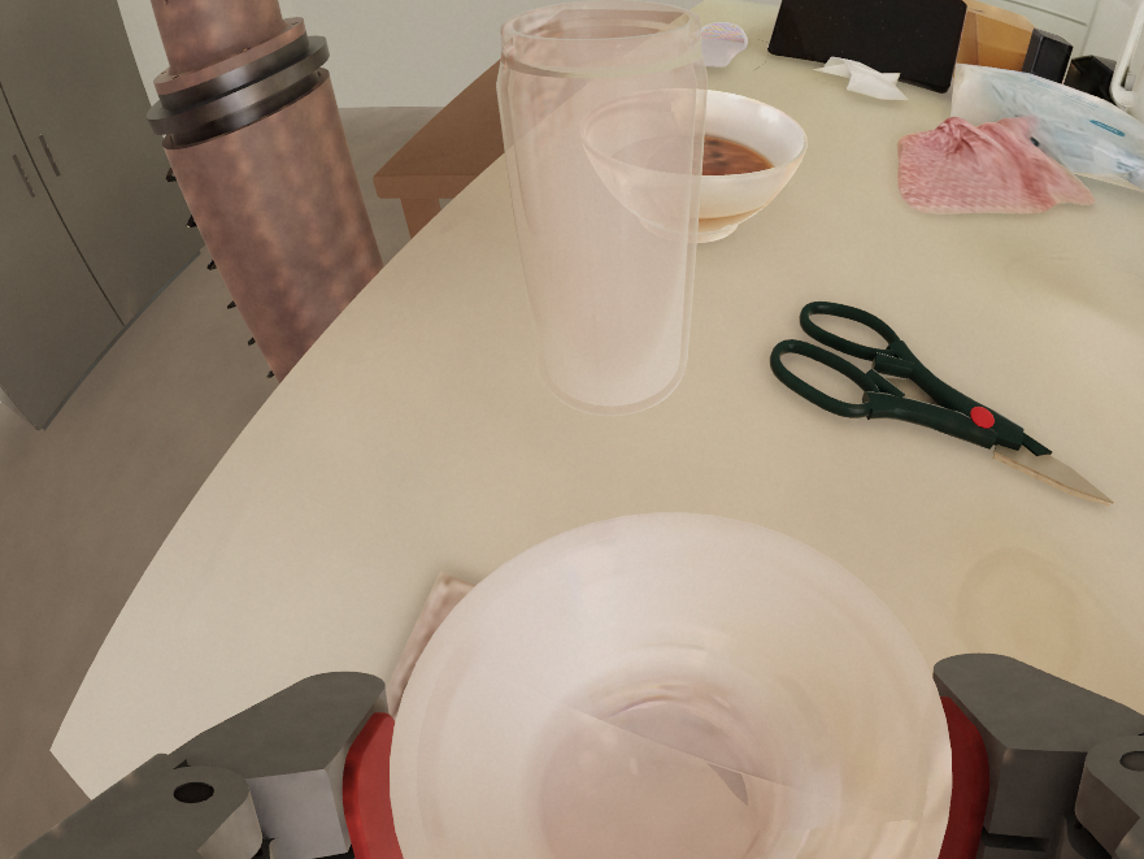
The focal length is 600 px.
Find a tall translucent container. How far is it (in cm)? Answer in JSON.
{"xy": [640, 87], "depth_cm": 17.2}
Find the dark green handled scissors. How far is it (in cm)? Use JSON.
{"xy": [1018, 451], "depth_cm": 27.6}
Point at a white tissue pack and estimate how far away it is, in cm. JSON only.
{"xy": [1095, 150], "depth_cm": 49.1}
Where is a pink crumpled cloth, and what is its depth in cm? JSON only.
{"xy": [1013, 173], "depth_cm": 47.2}
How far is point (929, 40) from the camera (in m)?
0.639
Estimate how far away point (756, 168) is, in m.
0.390
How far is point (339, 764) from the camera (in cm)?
7.2
